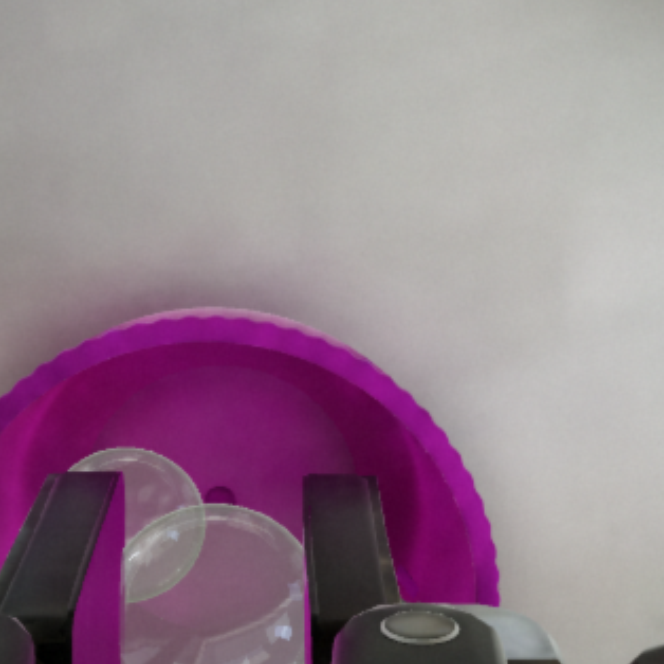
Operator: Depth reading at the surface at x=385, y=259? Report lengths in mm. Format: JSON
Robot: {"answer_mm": 183}
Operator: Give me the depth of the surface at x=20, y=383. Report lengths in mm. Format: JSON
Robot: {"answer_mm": 148}
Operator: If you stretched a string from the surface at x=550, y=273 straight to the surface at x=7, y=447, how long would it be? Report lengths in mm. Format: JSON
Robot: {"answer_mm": 68}
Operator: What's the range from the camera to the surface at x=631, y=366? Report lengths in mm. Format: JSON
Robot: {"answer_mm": 187}
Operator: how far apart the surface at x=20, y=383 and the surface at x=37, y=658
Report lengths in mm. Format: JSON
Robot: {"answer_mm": 42}
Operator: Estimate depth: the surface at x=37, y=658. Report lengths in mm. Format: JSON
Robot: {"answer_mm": 112}
